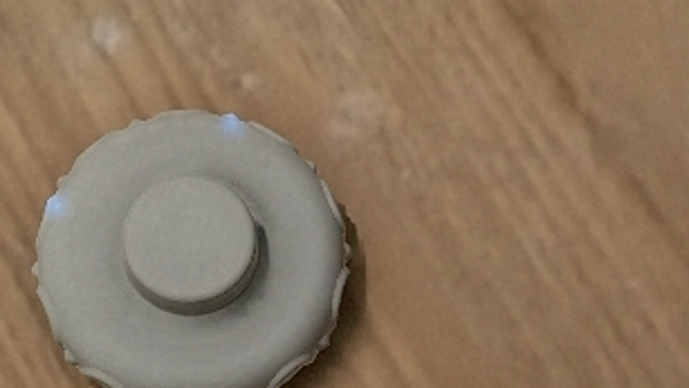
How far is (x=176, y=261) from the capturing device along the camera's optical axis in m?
0.462

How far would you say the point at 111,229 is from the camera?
0.473 m

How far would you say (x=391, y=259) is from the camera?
491 mm

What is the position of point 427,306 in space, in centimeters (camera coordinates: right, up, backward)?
(1.7, -2.2, -48.8)

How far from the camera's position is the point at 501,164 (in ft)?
1.633

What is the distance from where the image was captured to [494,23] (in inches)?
19.95

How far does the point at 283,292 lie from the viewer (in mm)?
470

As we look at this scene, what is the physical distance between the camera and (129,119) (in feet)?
1.634

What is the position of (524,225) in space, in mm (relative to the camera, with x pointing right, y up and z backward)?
(36, -6, -494)

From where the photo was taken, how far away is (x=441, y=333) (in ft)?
1.597

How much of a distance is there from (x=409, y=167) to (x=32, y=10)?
0.279 ft

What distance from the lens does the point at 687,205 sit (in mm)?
496

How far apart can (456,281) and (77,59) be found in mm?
91

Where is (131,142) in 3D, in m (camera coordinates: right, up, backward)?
(-0.042, 0.010, -0.479)

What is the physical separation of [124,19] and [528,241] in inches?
3.75
